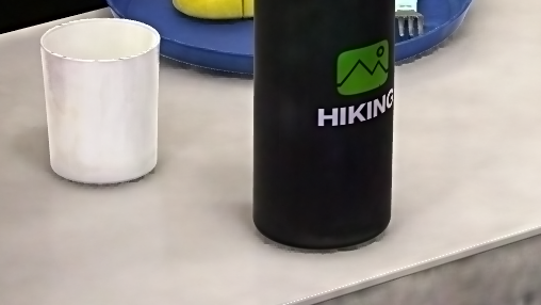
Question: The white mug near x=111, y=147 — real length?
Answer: roughly 11 centimetres

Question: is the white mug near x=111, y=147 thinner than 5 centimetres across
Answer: no

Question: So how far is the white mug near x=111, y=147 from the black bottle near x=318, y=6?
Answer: roughly 21 centimetres

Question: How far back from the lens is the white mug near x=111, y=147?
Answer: roughly 265 centimetres

